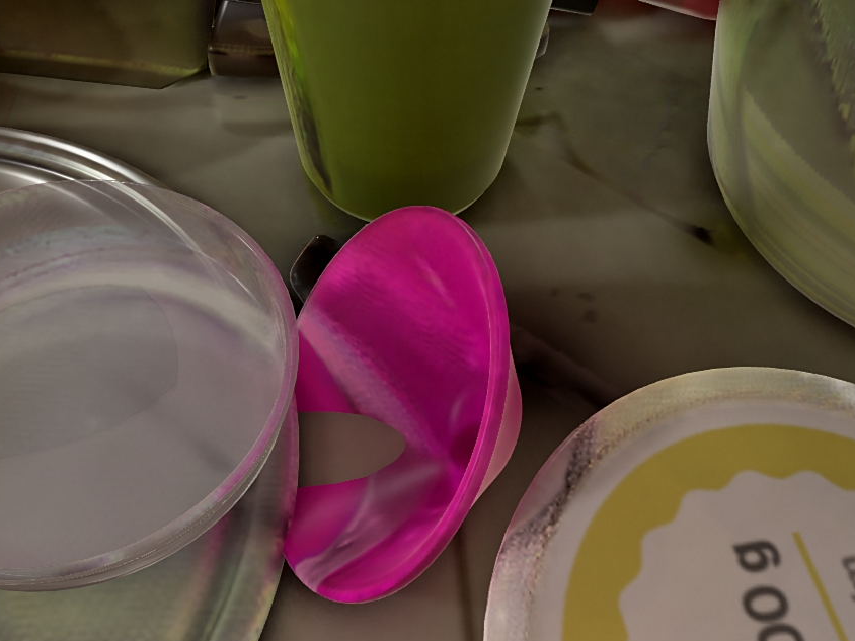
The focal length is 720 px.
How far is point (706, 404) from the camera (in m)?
0.146
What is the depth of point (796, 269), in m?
0.209
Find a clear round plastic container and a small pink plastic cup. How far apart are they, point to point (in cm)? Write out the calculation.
Clear round plastic container: at (10, 368), depth ≈ 18.4 cm
Small pink plastic cup: at (452, 381), depth ≈ 19.3 cm
Offset in the image plane ≈ 11.4 cm
Depth offset = 19.3 - 18.4 = 0.9 cm
Distance = √(offset in the image plane² + depth offset²) = √(11.4² + 0.9²) = 11.4 cm
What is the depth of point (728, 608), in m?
0.127
